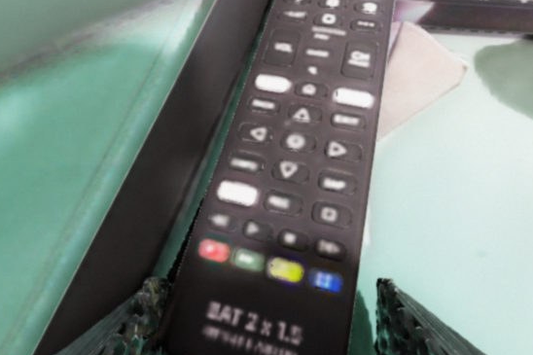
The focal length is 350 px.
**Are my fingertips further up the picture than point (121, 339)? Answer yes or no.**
yes

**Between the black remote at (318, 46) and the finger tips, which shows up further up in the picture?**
the black remote at (318, 46)

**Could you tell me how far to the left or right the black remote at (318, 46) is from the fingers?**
right by 1.6 cm

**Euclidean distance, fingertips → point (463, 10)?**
about 14.6 cm

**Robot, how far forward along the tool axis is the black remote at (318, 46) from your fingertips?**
about 5.2 cm

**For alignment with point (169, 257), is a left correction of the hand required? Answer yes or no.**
yes

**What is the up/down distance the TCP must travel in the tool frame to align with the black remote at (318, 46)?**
up by 6.1 cm

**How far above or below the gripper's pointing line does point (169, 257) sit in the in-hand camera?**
up by 0.6 cm

